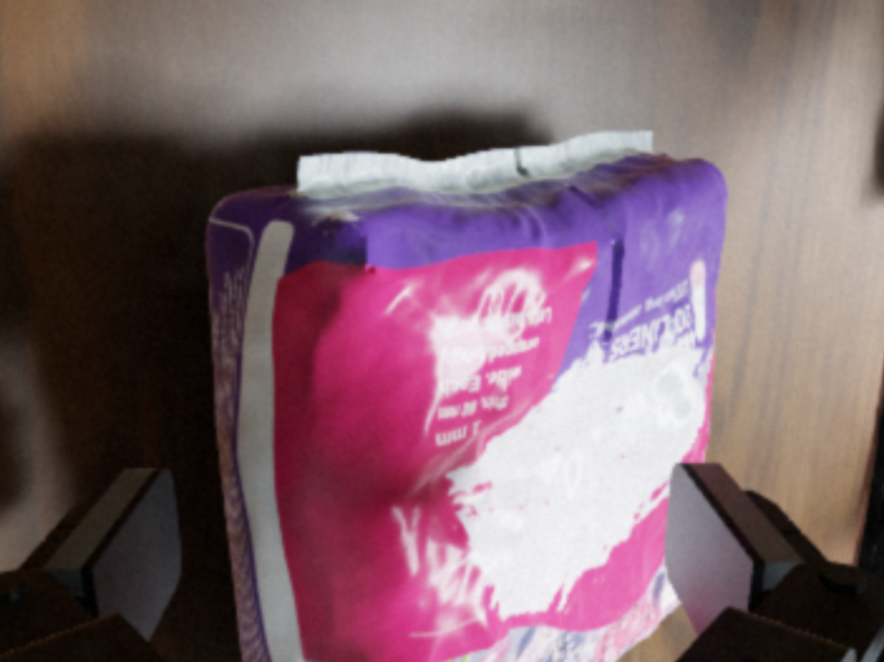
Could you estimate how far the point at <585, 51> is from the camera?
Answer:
0.233 m.
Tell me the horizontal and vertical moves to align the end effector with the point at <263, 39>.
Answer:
Left by 0.031 m; up by 0.080 m.
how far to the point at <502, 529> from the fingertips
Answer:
0.019 m.
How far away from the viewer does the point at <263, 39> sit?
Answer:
0.171 m.
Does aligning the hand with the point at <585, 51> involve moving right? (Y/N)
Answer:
Y.
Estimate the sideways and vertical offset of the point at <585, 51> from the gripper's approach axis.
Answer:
Right by 0.045 m; up by 0.082 m.
